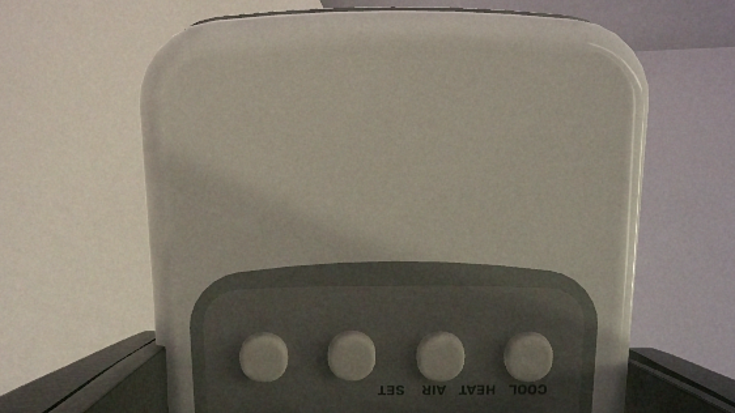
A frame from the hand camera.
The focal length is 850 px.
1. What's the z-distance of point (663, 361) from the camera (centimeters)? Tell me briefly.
9.3 cm from the camera.
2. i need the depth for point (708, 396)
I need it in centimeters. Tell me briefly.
About 7.9 cm from the camera.
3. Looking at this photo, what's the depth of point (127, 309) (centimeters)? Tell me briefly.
38.0 cm, roughly.
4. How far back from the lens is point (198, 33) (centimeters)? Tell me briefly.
8.6 cm from the camera.
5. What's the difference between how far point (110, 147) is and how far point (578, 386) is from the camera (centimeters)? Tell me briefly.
About 27.1 cm further away.
